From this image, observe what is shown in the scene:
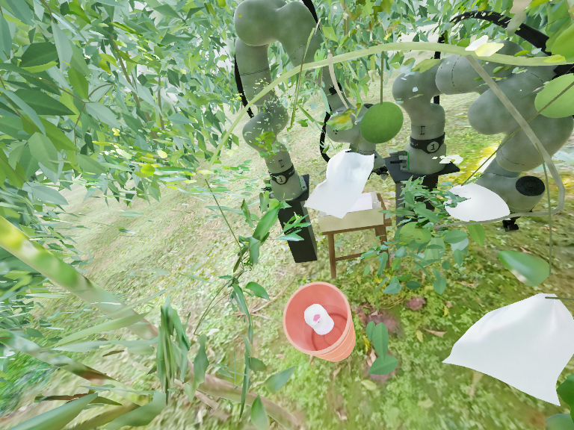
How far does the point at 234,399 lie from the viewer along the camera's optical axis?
2.513ft

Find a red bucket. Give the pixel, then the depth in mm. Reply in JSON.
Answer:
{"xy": [321, 293], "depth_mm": 1037}

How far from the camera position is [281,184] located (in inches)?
40.87

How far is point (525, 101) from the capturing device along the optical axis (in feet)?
1.628

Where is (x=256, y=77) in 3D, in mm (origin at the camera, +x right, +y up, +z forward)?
(-104, 472, 786)

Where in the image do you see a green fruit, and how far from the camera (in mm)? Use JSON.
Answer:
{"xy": [389, 124], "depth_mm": 374}

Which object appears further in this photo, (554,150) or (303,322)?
(303,322)

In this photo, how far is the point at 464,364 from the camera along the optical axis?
359 mm

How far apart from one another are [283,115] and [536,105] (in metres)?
0.766

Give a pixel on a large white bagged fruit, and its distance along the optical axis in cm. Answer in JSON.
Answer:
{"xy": [345, 182], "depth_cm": 41.9}

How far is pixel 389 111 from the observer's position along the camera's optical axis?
370mm

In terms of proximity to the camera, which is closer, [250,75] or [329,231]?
[250,75]

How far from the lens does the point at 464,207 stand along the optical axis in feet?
1.625

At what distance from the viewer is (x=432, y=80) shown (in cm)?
75.4

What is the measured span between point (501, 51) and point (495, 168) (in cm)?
43.2

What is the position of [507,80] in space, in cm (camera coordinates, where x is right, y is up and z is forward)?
(49.9, 30.5, 51.8)

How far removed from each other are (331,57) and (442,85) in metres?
0.534

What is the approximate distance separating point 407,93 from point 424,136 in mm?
188

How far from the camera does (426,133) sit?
86.1cm
